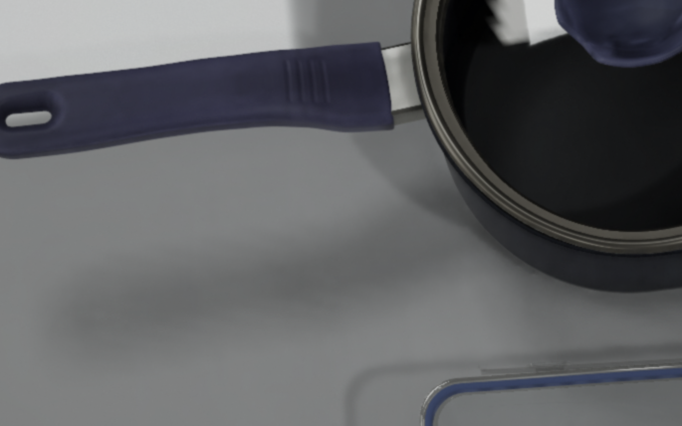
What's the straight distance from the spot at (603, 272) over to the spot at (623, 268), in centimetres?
1 centimeter
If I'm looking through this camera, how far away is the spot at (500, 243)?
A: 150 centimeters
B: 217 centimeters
A
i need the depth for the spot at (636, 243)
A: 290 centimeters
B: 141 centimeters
B
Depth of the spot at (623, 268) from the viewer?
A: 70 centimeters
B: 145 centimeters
B
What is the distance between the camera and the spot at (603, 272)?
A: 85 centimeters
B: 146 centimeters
B
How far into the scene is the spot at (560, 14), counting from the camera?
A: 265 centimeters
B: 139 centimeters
B
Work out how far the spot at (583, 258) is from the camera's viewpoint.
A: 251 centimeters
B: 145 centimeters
B
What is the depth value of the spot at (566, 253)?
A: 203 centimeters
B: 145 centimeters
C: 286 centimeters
B
